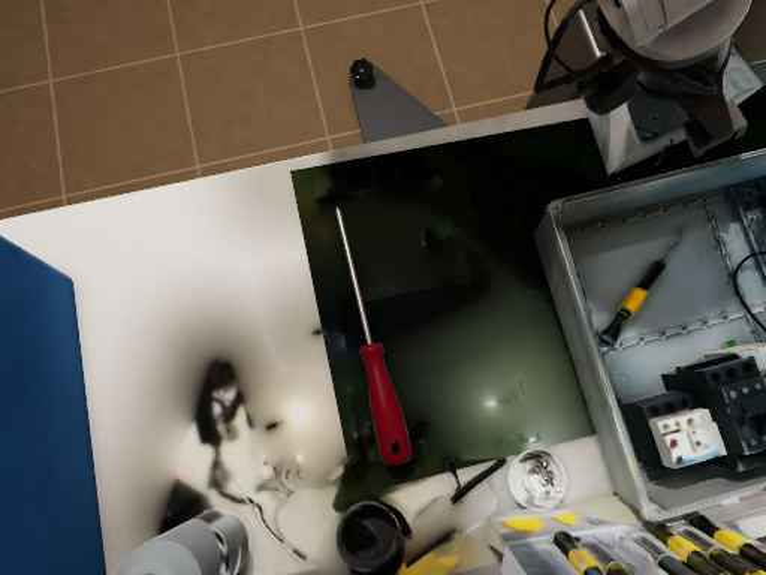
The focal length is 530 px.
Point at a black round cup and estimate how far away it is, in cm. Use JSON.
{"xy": [371, 548], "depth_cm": 47.7}
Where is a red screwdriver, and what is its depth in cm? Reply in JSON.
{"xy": [395, 426], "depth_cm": 47.5}
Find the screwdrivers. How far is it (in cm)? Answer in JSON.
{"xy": [748, 547], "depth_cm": 36.1}
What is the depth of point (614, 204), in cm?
49.7
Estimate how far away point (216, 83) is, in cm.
152.8
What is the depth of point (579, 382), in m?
0.512
